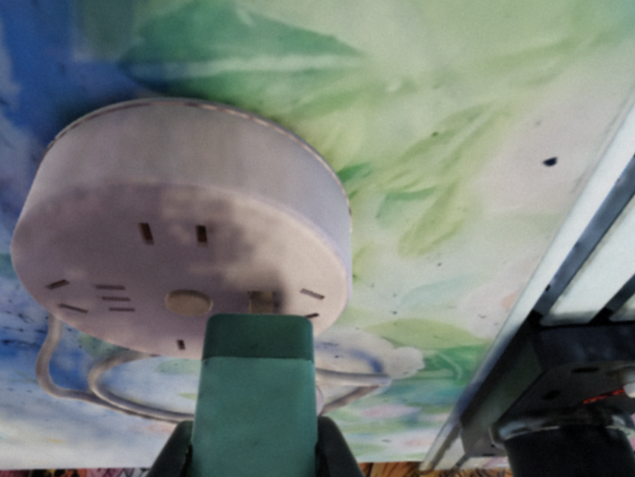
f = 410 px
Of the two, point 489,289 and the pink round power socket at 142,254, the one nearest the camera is the pink round power socket at 142,254.
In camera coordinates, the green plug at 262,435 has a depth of 8.0 centimeters.
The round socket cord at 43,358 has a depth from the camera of 18.0 centimeters.
